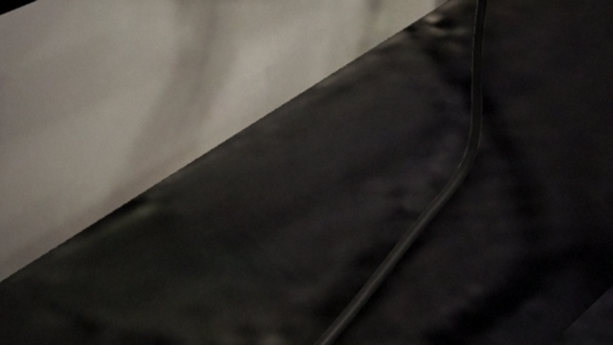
From where the picture was taken, the spot at (377, 100) is about 13 inches away.
The distance between the lens and the spot at (599, 134) is 12 inches.
The distance from the spot at (377, 100) to the spot at (79, 8) is 9 inches.
Measured from the camera, the farther of the spot at (231, 295) and the spot at (42, 132) is the spot at (42, 132).
The camera is separated from the spot at (79, 8) by 19 inches.
